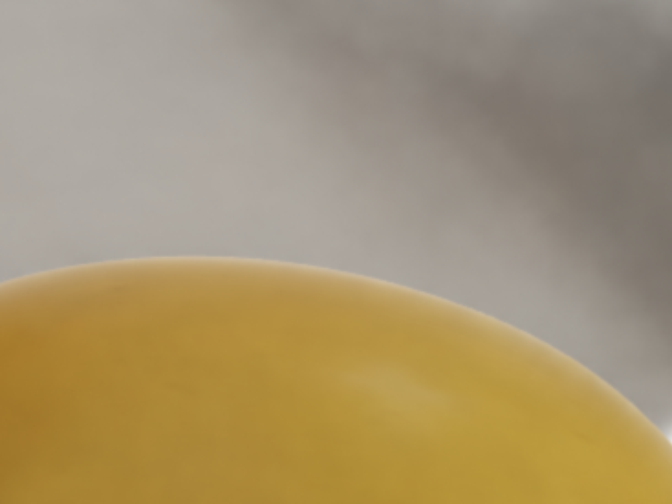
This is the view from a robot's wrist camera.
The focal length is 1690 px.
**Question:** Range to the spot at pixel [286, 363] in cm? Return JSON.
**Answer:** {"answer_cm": 9.4}

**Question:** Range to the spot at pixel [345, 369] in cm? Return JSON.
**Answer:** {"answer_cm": 9.4}

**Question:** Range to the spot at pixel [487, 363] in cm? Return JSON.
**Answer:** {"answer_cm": 9.9}

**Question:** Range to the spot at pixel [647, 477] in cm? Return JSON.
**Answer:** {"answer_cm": 10.0}

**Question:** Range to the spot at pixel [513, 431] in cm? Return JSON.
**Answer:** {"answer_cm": 9.5}

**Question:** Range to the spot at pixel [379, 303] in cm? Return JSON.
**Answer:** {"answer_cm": 10.2}

